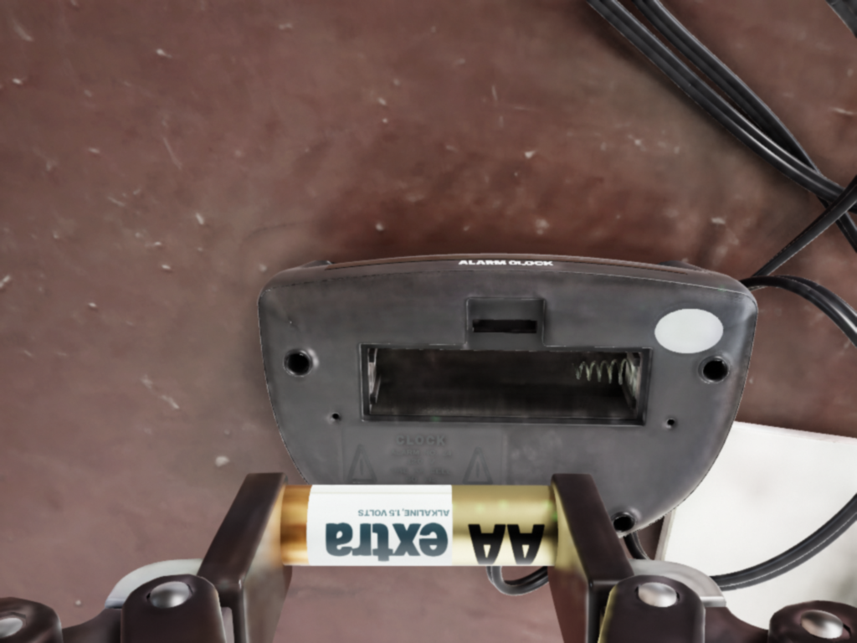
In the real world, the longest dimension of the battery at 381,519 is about 5 centimetres.
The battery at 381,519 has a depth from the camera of 14 centimetres.
